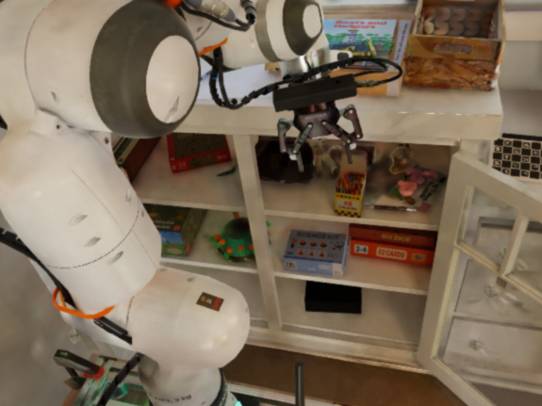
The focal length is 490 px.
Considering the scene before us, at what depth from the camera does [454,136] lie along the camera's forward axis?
1078 millimetres

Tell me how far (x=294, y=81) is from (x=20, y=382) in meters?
1.157

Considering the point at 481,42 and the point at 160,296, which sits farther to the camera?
the point at 481,42

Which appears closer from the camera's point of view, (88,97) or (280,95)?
(88,97)

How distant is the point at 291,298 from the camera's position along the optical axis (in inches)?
75.93

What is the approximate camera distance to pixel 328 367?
1.816 m

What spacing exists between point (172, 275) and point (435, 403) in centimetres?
141.2

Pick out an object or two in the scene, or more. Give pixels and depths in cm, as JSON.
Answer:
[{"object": "brown wooden crate", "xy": [439, 47], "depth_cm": 124.1}, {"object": "yellow crayon box", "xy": [351, 179], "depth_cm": 135.4}, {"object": "red game box", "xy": [417, 253], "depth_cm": 157.7}, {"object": "blue box", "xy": [316, 256], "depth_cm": 159.6}]

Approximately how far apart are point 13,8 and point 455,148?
122.9 cm

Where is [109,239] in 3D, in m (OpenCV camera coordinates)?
(-0.145, 0.033, 0.439)

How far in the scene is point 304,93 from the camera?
77.3cm

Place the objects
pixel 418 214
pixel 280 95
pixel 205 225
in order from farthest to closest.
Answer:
pixel 205 225
pixel 418 214
pixel 280 95

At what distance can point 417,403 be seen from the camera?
66.57 inches

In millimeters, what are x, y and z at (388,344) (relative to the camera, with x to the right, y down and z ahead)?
(417, 500, 1755)

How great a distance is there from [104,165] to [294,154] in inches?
20.77

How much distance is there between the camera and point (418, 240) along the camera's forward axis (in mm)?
1555

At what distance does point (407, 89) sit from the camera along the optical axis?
1134 mm

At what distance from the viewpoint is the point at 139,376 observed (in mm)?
684
